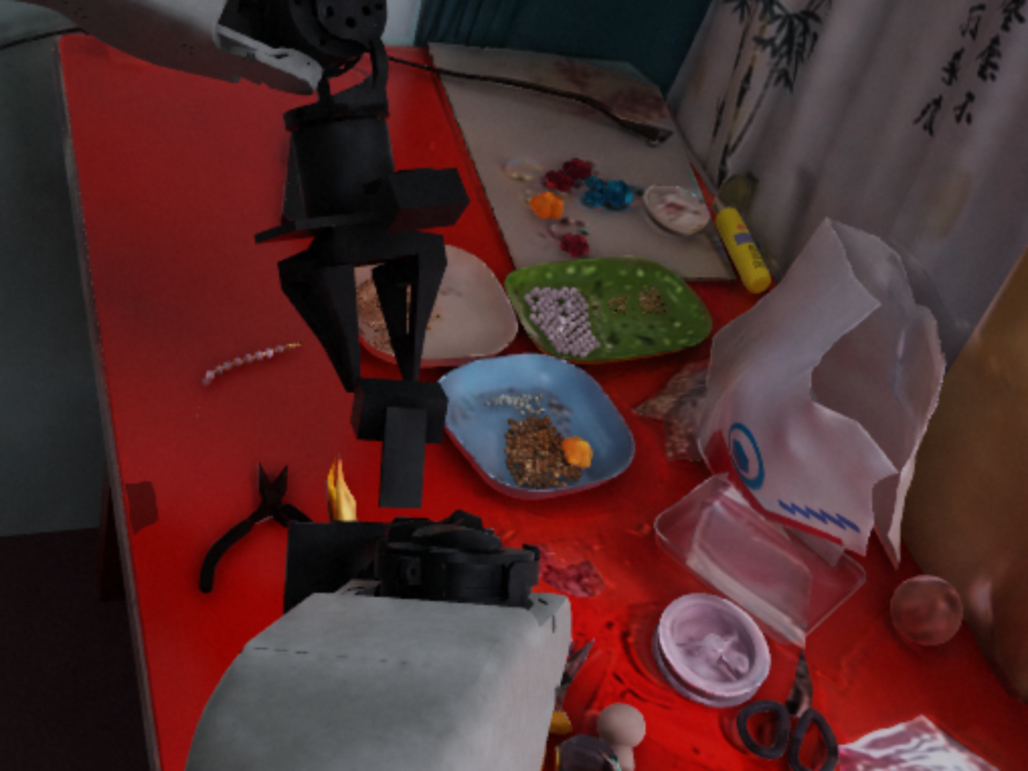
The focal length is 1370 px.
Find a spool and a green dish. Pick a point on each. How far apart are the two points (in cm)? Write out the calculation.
Spool: pixel (695, 642), depth ~ 90.7 cm
Green dish: pixel (597, 278), depth ~ 117.2 cm
Difference across the image ~ 26.7 cm
Depth difference = 117.2 - 90.7 = 26.5 cm
Straight-line distance = sqrt(difference across the image**2 + depth difference**2) = sqrt(26.7**2 + 26.5**2) = 37.6 cm
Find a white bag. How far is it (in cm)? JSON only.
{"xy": [810, 476], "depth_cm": 91.7}
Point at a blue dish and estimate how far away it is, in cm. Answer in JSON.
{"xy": [488, 377], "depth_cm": 103.1}
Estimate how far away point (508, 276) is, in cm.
111.9
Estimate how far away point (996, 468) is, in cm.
94.6
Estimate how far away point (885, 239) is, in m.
1.071
